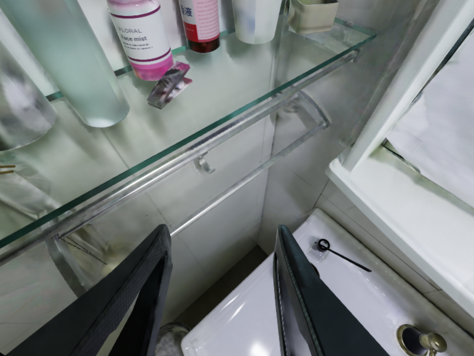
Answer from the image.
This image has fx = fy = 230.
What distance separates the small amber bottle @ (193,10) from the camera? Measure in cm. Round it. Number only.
23
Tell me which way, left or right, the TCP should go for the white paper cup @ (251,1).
right
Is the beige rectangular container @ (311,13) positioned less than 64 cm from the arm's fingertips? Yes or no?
yes
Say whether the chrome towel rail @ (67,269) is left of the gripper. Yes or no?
yes
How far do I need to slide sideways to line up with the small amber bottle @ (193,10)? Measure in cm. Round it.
4 left
